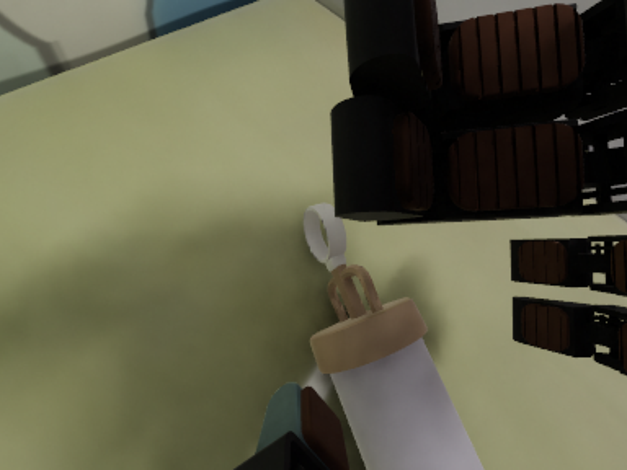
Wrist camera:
Operator: Depth reading at the spot at pixel (552, 72), in centimeters?
Robot: About 5.6 centimetres.
Operator: please estimate depth for the white cylinder seen at (410, 395)
Use centimeters.
Robot: About 10.4 centimetres.
Operator: How much distance separates the camera from the spot at pixel (291, 57), in centimeters?
Robot: About 25.5 centimetres.
Operator: From where the camera sits, does the spot at pixel (149, 274) lie nearer than the spot at pixel (134, 381)?
Robot: No.
Operator: Camera distance of the spot at pixel (224, 289), in centimeters?
Robot: About 15.0 centimetres.
Operator: Let me know the depth of the spot at pixel (170, 281). Use centimeters.
Robot: About 14.5 centimetres.
Operator: Report the depth value at the spot at pixel (322, 70). Use centimeters.
Robot: About 25.9 centimetres.
Operator: Now find how far the spot at pixel (224, 289) is from the white cylinder seen at (410, 395). Use centimeters.
Robot: About 10.4 centimetres.
